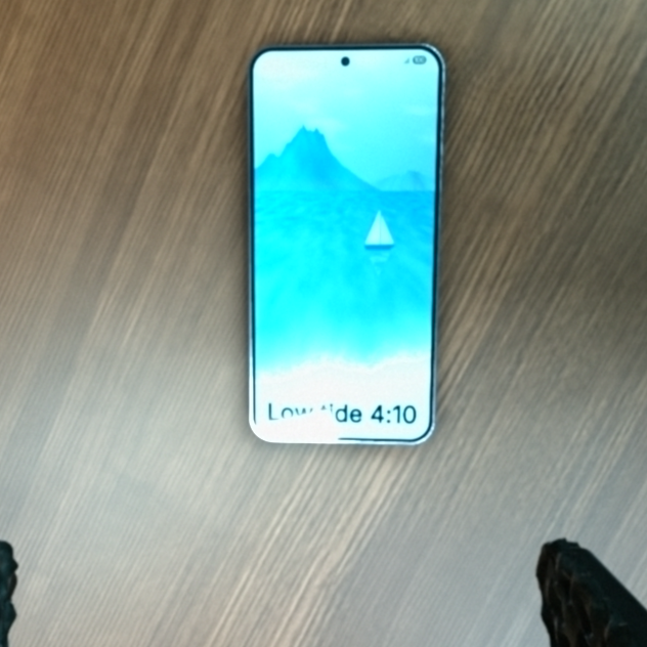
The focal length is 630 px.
How far back from the lens is the phone at column 351, row 152, in m?
The depth is 0.230 metres.
Compute the depth of the surface at column 491, row 431 in camera coordinates. I need it in m.
Roughly 0.254 metres.
How far does the surface at column 492, row 558 lie from the point of view of this shot, in m?
Roughly 0.262 metres from the viewpoint.
Guess how far the surface at column 385, row 498 is from the lens. I need it in m.
Somewhere near 0.258 metres.
